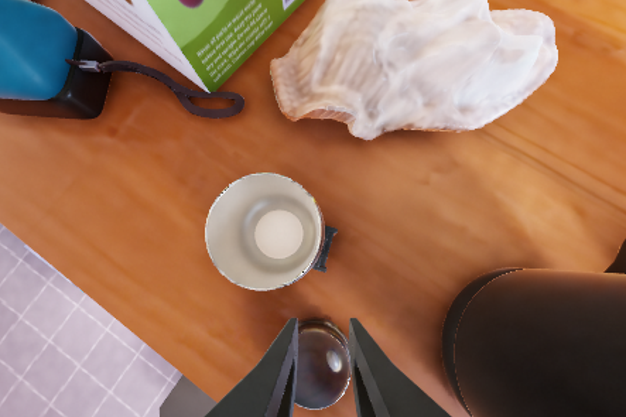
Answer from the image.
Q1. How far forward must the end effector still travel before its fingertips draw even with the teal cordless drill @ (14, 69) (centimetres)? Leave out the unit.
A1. 11.7

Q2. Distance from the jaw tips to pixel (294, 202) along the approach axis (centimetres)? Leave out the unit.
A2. 10.2

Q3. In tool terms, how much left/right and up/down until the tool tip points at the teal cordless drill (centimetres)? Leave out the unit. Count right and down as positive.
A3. [-23.1, -12.7]

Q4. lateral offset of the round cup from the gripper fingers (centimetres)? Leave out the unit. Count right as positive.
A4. -4.2

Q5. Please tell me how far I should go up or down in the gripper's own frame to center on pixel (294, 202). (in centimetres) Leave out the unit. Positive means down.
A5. -2.9

